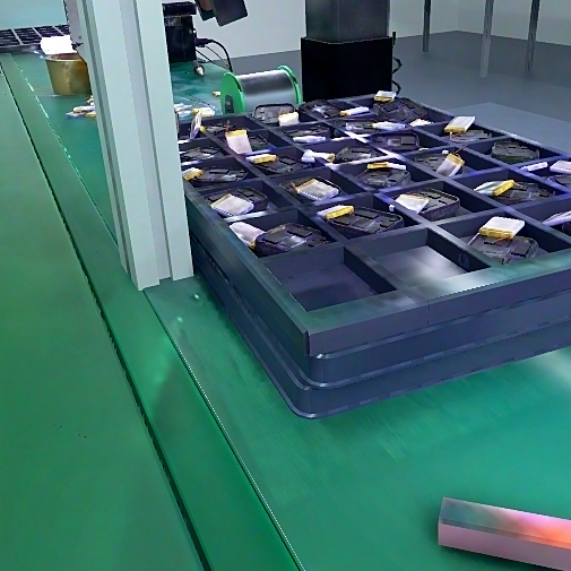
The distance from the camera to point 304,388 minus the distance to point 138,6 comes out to -66mm.
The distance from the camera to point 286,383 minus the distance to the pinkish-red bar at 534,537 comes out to 103mm.
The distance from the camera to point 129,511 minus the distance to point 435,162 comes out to -247mm.
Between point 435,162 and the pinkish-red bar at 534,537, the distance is 351mm.
